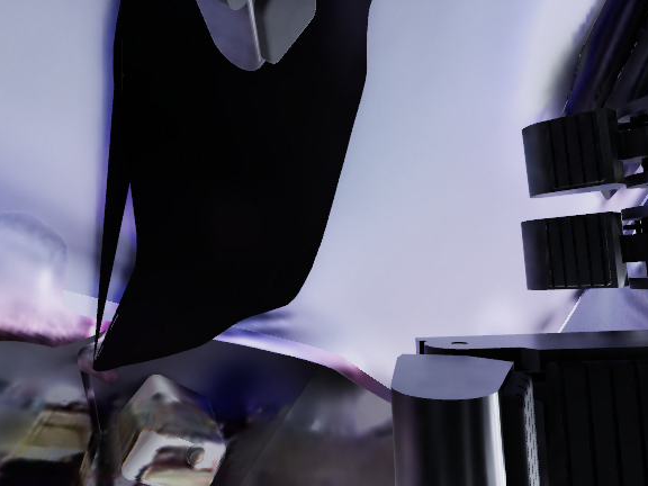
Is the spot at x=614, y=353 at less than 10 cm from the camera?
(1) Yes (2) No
(1)
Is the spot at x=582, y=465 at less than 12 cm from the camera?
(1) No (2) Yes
(2)
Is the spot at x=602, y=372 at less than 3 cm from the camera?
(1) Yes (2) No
(2)
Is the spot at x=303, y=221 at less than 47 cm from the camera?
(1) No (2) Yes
(2)
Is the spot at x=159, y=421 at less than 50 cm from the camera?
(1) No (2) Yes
(1)
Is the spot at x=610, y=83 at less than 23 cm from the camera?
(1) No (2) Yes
(1)
